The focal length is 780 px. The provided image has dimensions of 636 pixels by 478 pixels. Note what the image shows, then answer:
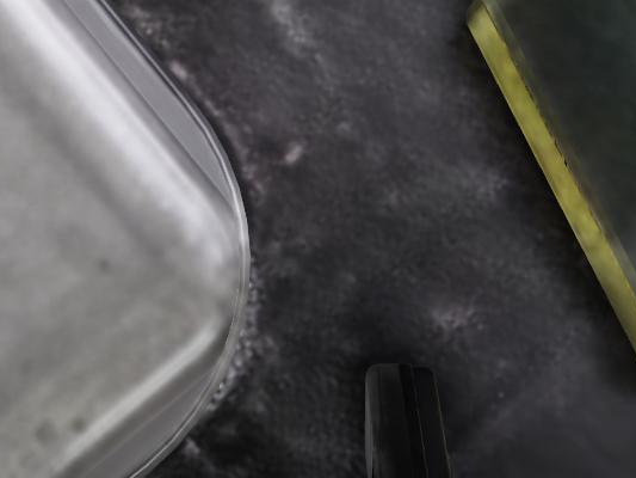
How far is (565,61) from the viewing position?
0.445 feet

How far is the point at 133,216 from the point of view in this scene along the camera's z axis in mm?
283

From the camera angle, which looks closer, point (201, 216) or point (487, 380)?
point (487, 380)

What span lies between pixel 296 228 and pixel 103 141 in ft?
0.506

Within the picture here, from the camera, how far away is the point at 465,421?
0.150 m

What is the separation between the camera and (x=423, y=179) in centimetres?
15.3

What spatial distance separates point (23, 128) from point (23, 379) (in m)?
0.090

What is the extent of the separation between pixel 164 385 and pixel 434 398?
0.158 m

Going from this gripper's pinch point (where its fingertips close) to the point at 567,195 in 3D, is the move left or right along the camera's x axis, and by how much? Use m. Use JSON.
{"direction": "right", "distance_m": 0.032}

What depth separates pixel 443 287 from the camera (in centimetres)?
15.2

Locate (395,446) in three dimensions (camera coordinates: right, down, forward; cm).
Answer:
(1.2, 3.2, 12.0)

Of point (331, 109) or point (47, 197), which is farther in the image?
point (47, 197)

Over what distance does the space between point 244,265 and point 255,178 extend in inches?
0.67

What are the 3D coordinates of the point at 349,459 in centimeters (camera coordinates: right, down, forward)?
(0.6, 4.2, 14.8)

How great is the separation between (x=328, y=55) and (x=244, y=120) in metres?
0.021

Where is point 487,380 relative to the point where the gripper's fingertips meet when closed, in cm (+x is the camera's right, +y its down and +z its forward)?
(1.8, -0.3, 0.6)

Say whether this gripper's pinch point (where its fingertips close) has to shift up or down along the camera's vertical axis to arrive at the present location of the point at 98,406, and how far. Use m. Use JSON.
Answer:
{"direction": "down", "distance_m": 0.028}

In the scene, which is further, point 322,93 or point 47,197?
point 47,197

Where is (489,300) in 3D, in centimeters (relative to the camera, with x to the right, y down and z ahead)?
(3.4, 1.2, 15.2)

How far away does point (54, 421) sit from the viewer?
0.275m

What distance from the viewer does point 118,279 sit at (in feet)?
0.926

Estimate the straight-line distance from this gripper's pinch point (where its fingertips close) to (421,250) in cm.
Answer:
3.0

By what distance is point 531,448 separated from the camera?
0.151 meters

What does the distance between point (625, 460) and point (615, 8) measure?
0.086 meters

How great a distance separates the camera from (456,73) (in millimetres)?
154
